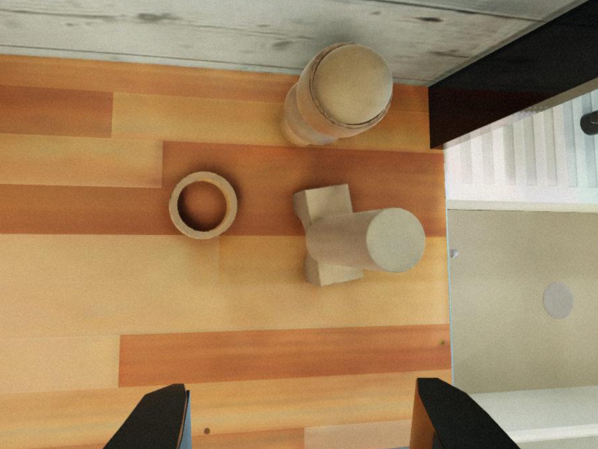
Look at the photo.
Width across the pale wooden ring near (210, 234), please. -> 42 millimeters
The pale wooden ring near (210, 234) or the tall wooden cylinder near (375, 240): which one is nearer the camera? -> the tall wooden cylinder
